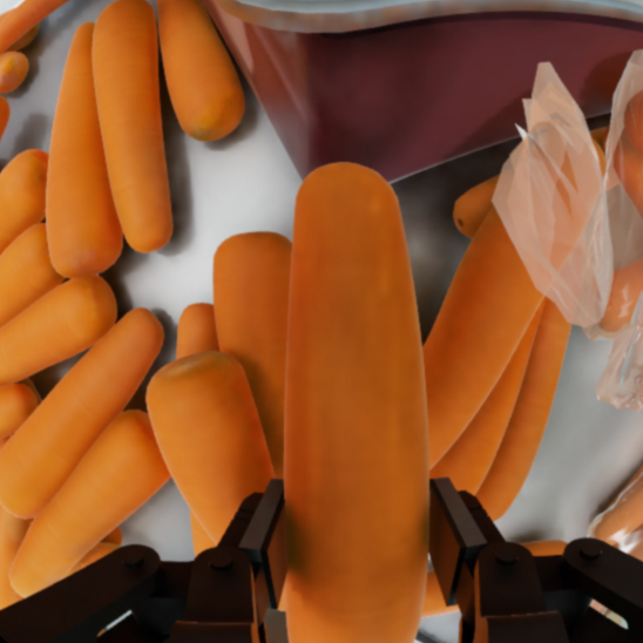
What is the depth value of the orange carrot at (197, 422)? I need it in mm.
103
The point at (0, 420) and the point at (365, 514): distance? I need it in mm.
212
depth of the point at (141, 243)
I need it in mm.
139
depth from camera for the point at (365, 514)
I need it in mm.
67
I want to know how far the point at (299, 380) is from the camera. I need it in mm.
75
